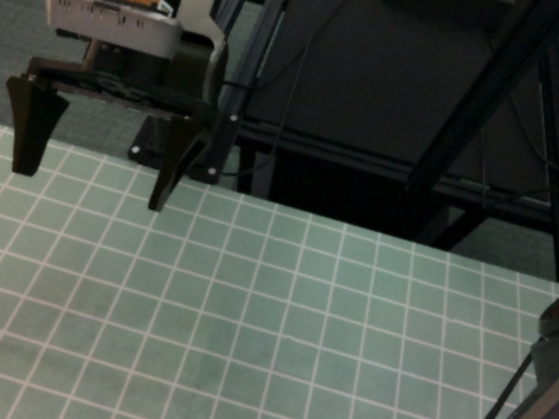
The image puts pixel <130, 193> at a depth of 0.562 metres.
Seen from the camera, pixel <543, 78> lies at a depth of 0.792 metres.
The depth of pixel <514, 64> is 0.427 metres.
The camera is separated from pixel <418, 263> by 0.564 metres.
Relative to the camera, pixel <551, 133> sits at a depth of 0.727 metres.
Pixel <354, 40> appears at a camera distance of 0.782 metres.
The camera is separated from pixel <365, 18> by 0.815 metres.
